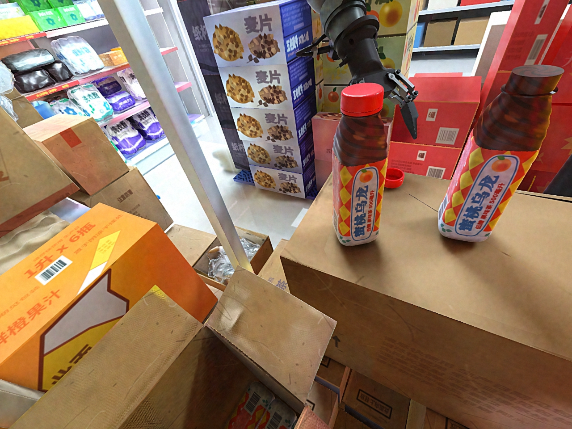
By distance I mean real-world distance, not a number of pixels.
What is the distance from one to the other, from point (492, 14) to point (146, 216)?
84.98 inches

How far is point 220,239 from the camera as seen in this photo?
2.177ft

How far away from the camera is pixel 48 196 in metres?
0.64

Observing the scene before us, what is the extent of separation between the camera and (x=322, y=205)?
429mm

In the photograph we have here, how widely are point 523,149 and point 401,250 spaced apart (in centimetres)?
17.0

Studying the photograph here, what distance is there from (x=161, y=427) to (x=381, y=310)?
0.34 metres

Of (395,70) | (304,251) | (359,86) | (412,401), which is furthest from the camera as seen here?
(412,401)

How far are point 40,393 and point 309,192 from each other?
154.9cm

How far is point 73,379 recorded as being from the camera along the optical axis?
282mm

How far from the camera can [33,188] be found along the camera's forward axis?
61.4 cm

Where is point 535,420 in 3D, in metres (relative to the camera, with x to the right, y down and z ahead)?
(0.343, 0.284, 0.333)

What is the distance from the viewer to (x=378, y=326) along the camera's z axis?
1.197ft

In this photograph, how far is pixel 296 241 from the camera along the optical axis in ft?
1.24

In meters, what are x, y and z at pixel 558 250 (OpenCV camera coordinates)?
(0.343, 0.045, 0.304)

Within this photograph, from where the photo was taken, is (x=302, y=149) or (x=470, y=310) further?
(x=302, y=149)

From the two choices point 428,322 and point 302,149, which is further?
point 302,149

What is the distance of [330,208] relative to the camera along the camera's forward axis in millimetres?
421
